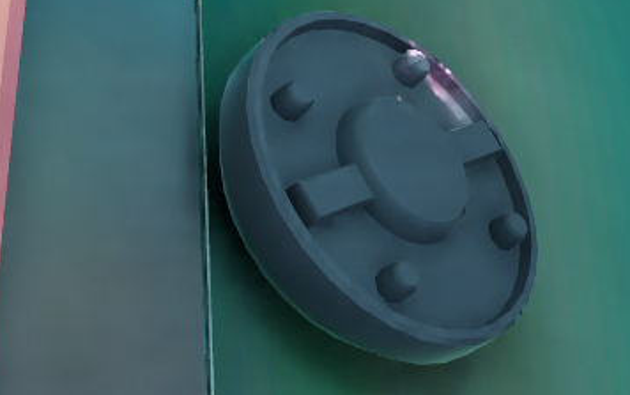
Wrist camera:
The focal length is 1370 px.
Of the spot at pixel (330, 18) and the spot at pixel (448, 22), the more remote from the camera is the spot at pixel (448, 22).
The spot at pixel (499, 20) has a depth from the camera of 34.3cm.
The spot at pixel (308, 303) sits 23.1cm from the camera.
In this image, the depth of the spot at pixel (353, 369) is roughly 25.0cm.
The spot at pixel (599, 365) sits 29.9cm from the camera.
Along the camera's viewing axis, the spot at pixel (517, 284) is 26.0cm out.
